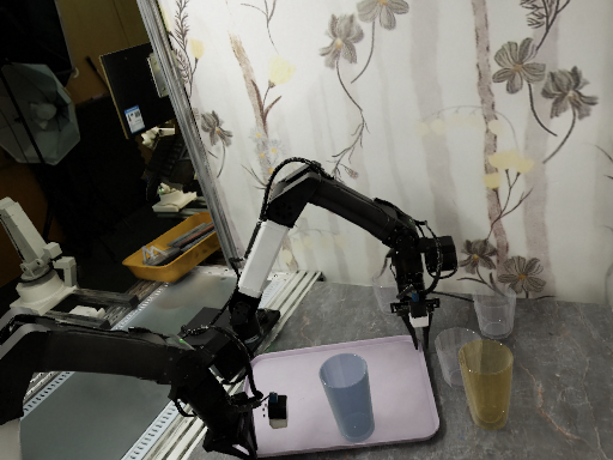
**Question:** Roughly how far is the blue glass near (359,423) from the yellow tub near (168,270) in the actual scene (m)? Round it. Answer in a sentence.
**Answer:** The blue glass near (359,423) and the yellow tub near (168,270) are 0.84 metres apart.

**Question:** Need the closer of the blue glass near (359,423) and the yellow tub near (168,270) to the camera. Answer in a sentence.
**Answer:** Between the blue glass near (359,423) and the yellow tub near (168,270), the lens is nearest to the blue glass.

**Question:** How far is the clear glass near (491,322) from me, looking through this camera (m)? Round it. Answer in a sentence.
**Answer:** From the lens, the clear glass near (491,322) is about 1.00 metres away.

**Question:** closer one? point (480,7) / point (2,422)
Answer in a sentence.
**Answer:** When point (480,7) and point (2,422) are compared by distance to the camera, the closer is point (2,422).

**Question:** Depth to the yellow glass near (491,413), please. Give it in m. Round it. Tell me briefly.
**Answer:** The depth of the yellow glass near (491,413) is 0.81 metres.

